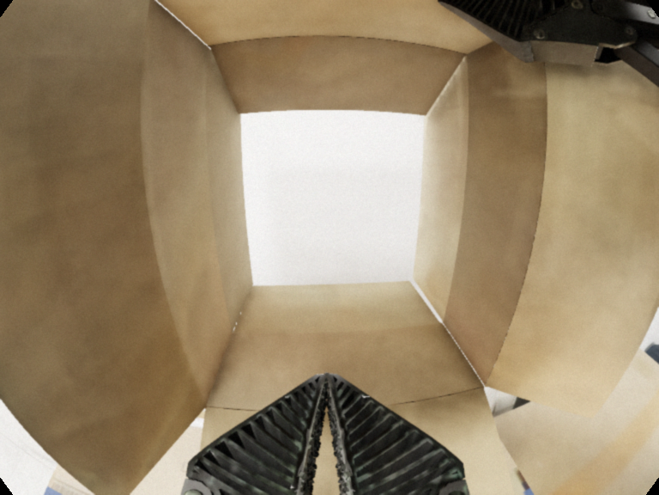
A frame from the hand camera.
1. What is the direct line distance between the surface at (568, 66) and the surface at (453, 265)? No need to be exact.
Approximately 0.18 m
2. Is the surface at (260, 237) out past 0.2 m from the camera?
Yes
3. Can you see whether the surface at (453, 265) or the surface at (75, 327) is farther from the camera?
The surface at (453, 265)
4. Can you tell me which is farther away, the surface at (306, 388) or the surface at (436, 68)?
The surface at (436, 68)
